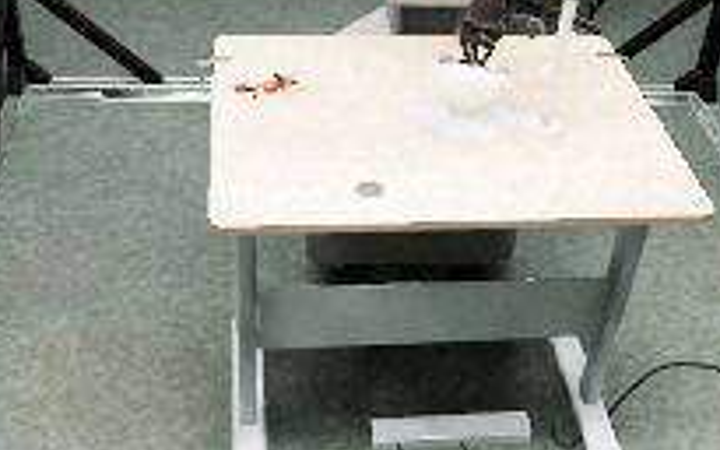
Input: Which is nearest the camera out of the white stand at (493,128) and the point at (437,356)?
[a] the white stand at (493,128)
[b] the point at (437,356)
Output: a
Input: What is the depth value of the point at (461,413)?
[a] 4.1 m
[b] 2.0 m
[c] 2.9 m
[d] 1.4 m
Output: b
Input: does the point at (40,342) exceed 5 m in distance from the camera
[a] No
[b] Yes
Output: a
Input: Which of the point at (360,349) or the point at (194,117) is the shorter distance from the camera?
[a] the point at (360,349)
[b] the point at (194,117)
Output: a
